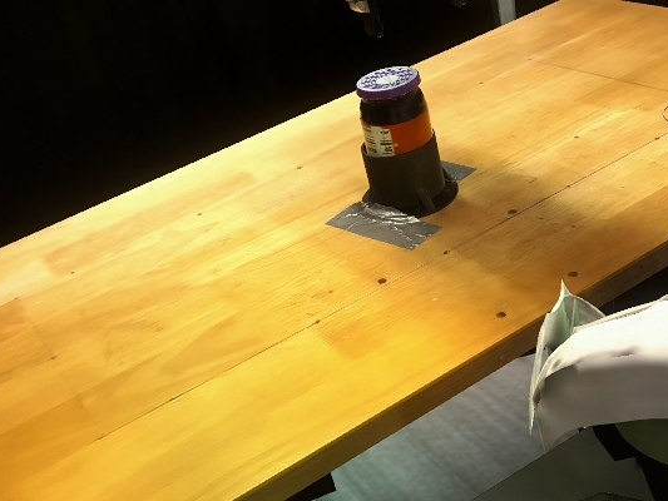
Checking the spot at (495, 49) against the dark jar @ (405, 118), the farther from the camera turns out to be the spot at (495, 49).
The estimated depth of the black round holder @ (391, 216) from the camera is 94.6 centimeters.
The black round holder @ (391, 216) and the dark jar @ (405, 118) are 10.6 centimeters apart.
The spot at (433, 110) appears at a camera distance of 116.9 centimeters.
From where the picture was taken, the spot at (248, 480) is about 66.3 centimeters away.
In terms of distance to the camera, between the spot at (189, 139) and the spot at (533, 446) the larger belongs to the spot at (533, 446).
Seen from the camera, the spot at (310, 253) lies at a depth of 92.6 centimeters.
